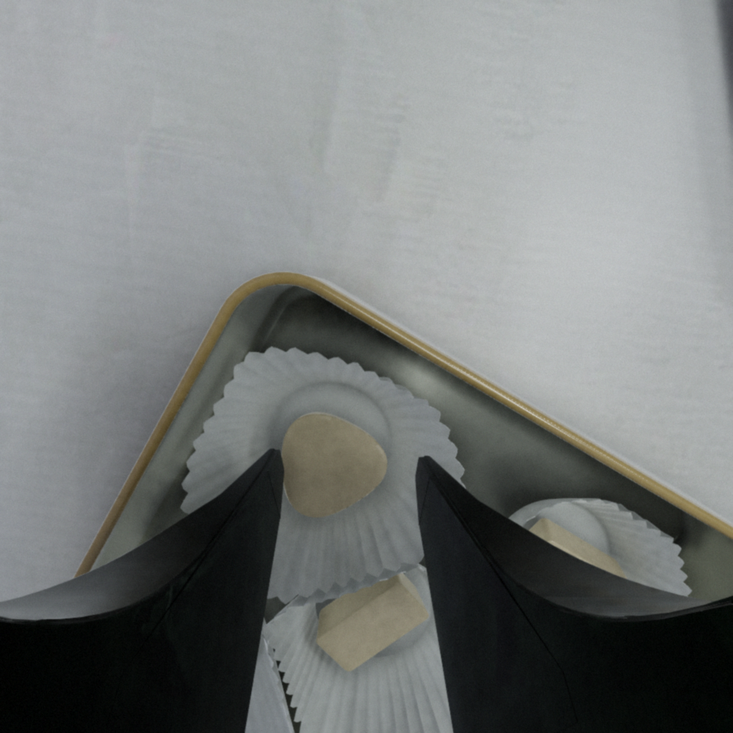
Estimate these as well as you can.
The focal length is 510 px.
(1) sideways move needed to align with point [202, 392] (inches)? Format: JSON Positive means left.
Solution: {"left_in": 1.5}
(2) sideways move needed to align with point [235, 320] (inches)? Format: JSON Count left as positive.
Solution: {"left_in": 1.0}
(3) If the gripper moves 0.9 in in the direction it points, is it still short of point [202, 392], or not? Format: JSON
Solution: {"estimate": false}
